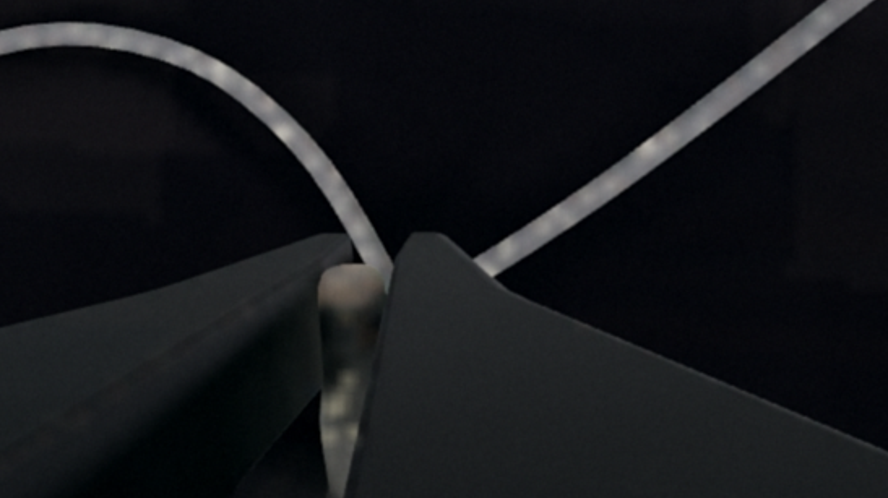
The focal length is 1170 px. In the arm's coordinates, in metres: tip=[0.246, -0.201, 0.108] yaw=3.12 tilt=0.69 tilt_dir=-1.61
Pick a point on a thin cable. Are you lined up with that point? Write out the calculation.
Thin cable: pixel (679, 133)
Where the gripper would land, going straight down: (420, 378)
Error right in the picture: about 0.034 m
Error up in the picture: about 0.029 m
Picture right, in the arm's axes = (cos(yaw), sin(yaw)) = (cos(3.12), sin(3.12)) = (-1.000, 0.022)
Picture up, in the arm's axes = (-sin(yaw), cos(yaw)) = (-0.022, -1.000)
Move = error right * picture right + error up * picture up = 0.034 * (-1.000, 0.022) + 0.029 * (-0.022, -1.000) = (-0.035, -0.028) m
Target = tip + move = (0.246, -0.201) + (-0.035, -0.028) = (0.211, -0.229) m
Length of the move = sqrt((-0.035)^2 + (-0.028)^2) = 0.045 m
Lined up (within 0.02 m)? 0.045 >= 0.02, so no
